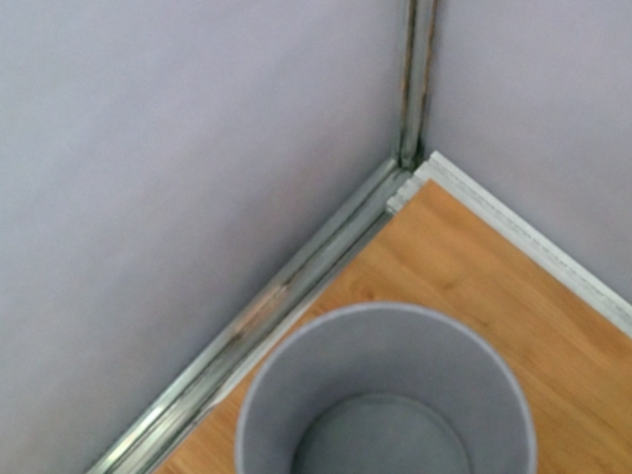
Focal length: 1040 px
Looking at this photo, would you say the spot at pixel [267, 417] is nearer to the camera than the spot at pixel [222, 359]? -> Yes.
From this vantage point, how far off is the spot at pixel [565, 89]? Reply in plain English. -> About 0.927 meters.
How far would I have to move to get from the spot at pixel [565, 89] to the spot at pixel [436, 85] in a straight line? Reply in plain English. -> I get 0.212 meters.
